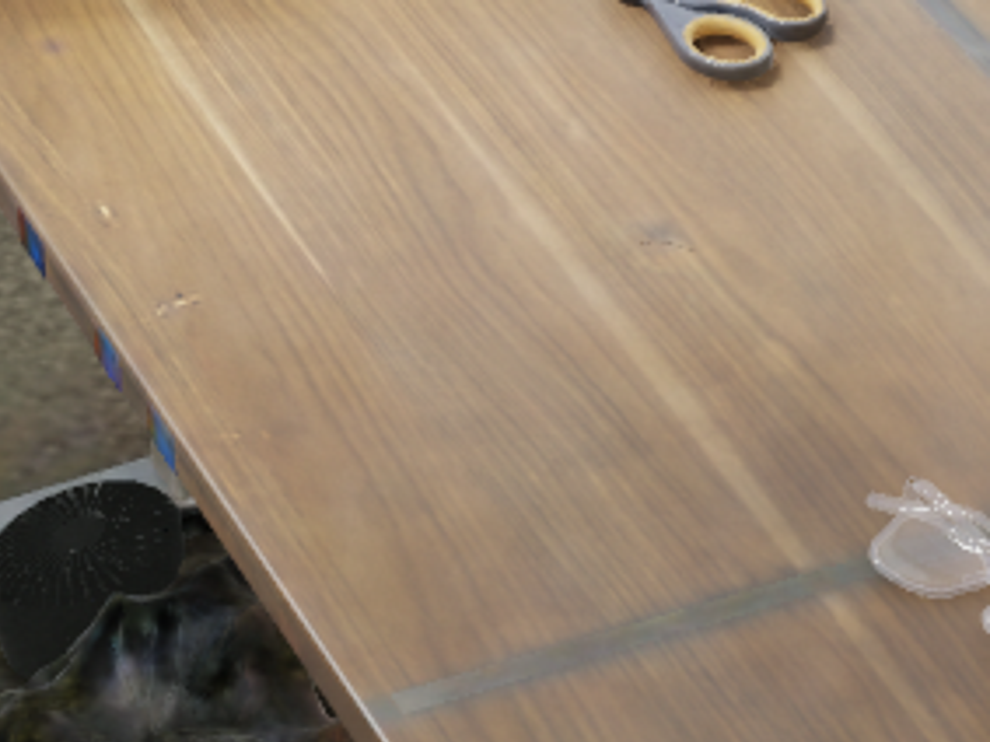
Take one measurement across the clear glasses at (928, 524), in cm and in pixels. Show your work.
Physical size: about 5.4 cm
Edge pixels: (928, 483), (928, 598)
Size in the image = 598 - 483 = 115 px
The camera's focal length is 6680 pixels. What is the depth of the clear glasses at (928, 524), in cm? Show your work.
Depth = focal length * physical size / size in the image = 6680 * 5.4 / 115 = 313.7 cm
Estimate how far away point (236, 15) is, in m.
3.34
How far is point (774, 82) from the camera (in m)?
3.27
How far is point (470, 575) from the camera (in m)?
2.97
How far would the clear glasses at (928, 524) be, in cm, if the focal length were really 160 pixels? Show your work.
Depth = focal length * physical size / size in the image = 160 * 5.4 / 115 = 7.5 cm
